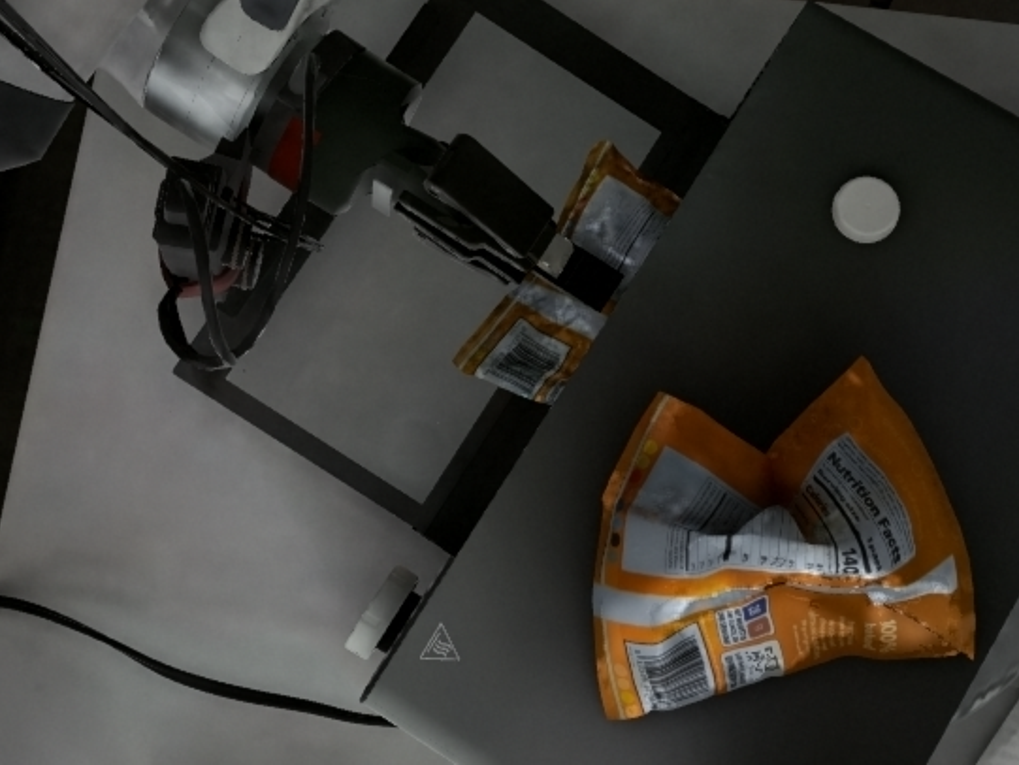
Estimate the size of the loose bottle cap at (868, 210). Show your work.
Physical span ≈ 2.8 cm
Opposite edges: (832, 210), (899, 210)
Span in the image = 899 - 832 = 67 px
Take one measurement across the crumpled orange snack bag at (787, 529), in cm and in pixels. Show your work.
Physical span ≈ 13.6 cm
Opposite edges: (595, 563), (949, 502)
Span in the image = √((949 - 595)² + (563 - 502)²) = 359 px
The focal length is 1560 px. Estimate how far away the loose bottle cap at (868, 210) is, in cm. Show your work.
Distance = focal length × physical span / span in the image = 1560 × 2.8 / 67 = 65.2 cm
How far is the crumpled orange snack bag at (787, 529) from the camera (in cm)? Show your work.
Distance = focal length × physical span / span in the image = 1560 × 13.6 / 359 = 59.1 cm
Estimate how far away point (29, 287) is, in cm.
164.5
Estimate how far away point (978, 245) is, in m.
0.656
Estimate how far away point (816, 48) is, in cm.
67.8
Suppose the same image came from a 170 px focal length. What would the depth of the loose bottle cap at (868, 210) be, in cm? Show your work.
Distance = focal length × physical span / span in the image = 170 × 2.8 / 67 = 7.1 cm
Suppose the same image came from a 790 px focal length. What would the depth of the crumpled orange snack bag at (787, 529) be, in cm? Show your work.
Distance = focal length × physical span / span in the image = 790 × 13.6 / 359 = 29.9 cm
